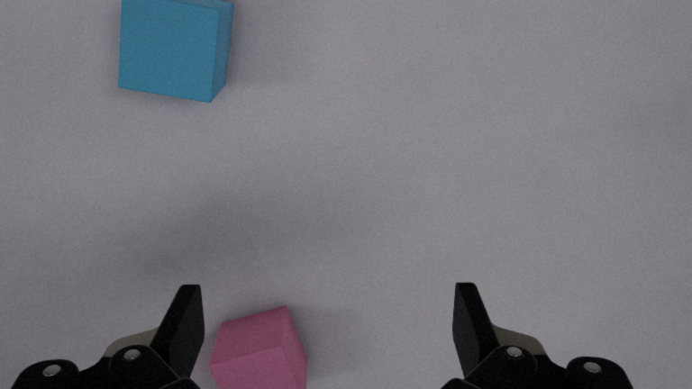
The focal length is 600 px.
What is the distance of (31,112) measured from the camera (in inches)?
17.68

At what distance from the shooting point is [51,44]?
1.415ft

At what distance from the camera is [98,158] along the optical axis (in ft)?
1.52

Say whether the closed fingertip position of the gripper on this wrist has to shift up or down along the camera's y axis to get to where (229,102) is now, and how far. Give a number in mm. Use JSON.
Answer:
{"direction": "up", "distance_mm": 104}

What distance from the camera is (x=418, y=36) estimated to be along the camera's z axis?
436mm

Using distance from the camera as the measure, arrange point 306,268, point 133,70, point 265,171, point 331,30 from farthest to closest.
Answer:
point 306,268 → point 265,171 → point 331,30 → point 133,70

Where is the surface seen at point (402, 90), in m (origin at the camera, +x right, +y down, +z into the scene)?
(0.043, -0.079, 0.450)

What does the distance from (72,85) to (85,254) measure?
5.54 inches

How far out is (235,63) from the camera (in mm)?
440

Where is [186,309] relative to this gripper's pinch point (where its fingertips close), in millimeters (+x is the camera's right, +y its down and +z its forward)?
(-43, 1, -32)

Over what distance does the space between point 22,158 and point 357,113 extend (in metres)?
0.26

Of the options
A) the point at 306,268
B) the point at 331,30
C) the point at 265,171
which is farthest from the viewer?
the point at 306,268

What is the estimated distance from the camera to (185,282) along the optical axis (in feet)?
1.66

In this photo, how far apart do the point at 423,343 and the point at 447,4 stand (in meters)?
0.29

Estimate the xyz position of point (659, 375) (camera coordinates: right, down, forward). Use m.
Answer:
(0.292, 0.169, 0.555)

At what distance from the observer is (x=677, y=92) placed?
456 mm

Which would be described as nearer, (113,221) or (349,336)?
(113,221)

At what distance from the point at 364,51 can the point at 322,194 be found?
0.12 m

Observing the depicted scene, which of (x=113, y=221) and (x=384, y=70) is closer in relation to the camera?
(x=384, y=70)

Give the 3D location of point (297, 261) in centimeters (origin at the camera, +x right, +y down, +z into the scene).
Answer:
(-4.1, 5.7, 50.1)

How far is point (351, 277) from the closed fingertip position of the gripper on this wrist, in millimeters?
297

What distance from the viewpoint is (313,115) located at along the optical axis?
17.94 inches

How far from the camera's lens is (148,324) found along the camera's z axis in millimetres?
520

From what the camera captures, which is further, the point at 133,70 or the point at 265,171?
the point at 265,171

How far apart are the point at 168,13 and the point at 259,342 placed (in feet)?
0.84

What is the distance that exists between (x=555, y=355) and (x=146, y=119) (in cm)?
40.9

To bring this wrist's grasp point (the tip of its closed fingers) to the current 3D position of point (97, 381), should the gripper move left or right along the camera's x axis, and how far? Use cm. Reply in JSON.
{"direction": "left", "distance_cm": 5.8}
